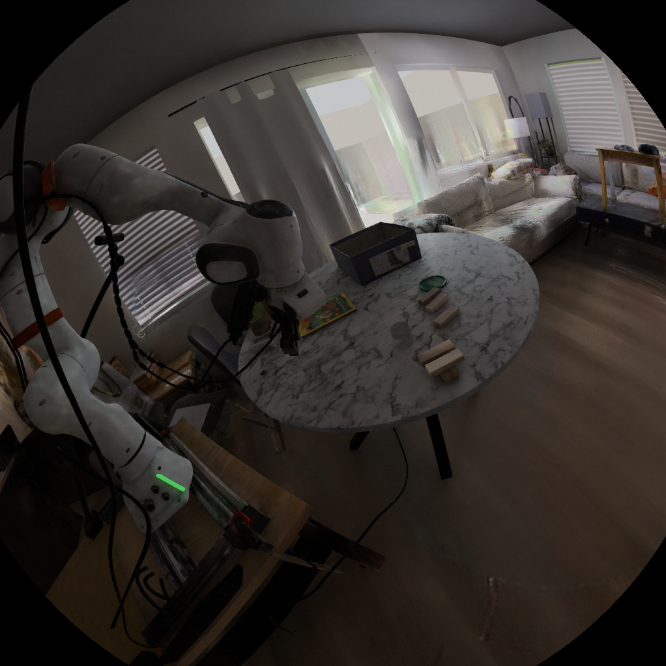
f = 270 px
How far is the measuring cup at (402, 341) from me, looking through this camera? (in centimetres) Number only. 58.8
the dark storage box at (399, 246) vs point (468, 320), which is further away dark storage box at (399, 246)
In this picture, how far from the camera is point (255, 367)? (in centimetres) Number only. 80.3
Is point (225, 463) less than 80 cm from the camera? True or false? True.
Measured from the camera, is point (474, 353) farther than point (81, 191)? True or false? True.
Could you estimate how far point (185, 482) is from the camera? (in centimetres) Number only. 45.7
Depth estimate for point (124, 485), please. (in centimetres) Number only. 38.2
